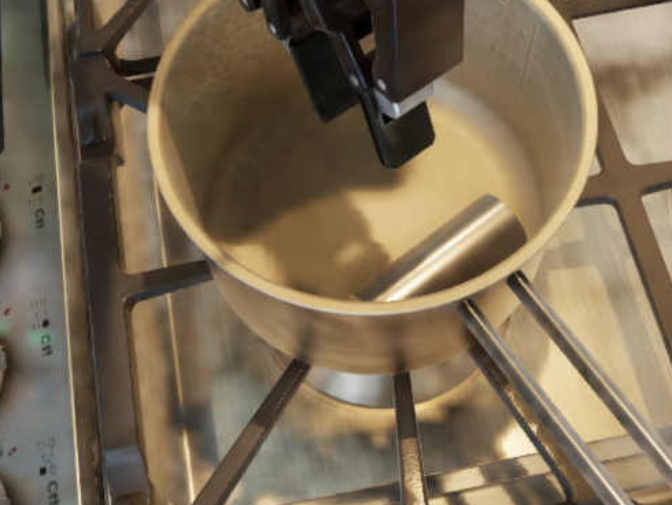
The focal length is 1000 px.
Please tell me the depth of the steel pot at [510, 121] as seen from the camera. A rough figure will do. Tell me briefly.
About 19 inches from the camera.
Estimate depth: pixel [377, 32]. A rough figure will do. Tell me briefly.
11 inches or so.
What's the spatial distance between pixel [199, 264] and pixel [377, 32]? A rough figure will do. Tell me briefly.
About 8 inches.
